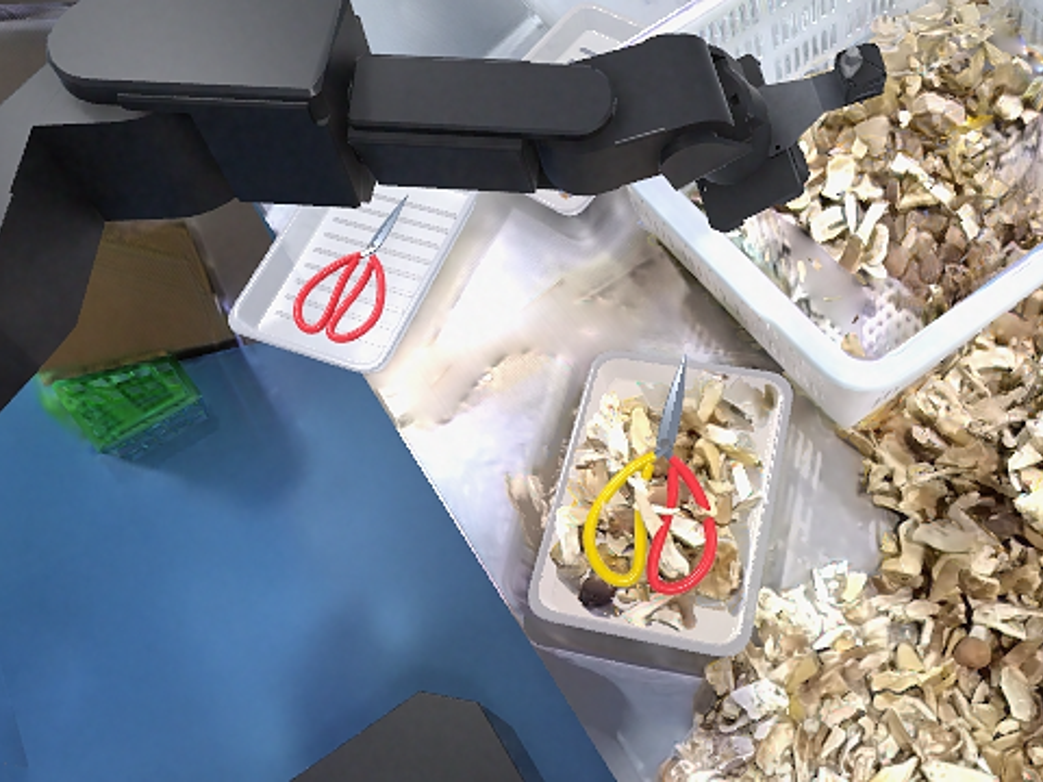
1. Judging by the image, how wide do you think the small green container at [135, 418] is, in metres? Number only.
0.22
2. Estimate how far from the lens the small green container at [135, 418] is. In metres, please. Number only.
1.97
